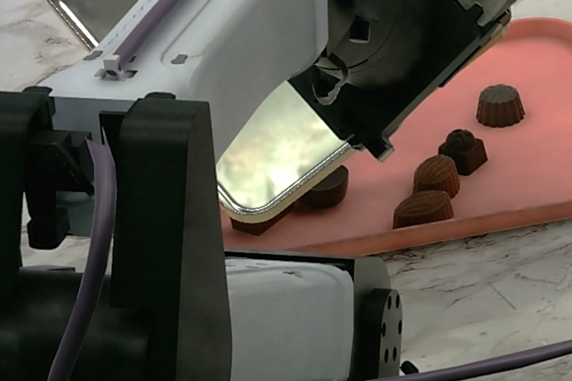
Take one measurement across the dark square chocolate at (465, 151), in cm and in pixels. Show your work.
Real span ≈ 2.6 cm
Edge pixels: (447, 134), (480, 166)
Span in pixels = √((480 - 447)² + (166 - 134)²) = 46 px
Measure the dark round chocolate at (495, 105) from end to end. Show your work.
Real span ≈ 2.7 cm
Edge pixels: (477, 105), (522, 105)
Span in pixels = 522 - 477 = 45 px
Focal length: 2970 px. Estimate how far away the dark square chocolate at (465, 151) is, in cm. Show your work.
Distance from the camera = focal length · real span / span in pixels = 2970 · 2.6 / 46 = 167.9 cm
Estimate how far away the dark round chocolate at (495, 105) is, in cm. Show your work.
Distance from the camera = focal length · real span / span in pixels = 2970 · 2.7 / 45 = 178.2 cm
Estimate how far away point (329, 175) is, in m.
1.664
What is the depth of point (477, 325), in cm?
155.5
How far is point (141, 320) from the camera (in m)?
1.041
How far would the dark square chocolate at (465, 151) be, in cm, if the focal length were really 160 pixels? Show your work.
Distance from the camera = focal length · real span / span in pixels = 160 · 2.6 / 46 = 9.0 cm
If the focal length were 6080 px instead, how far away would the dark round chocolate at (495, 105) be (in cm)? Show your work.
Distance from the camera = focal length · real span / span in pixels = 6080 · 2.7 / 45 = 364.8 cm
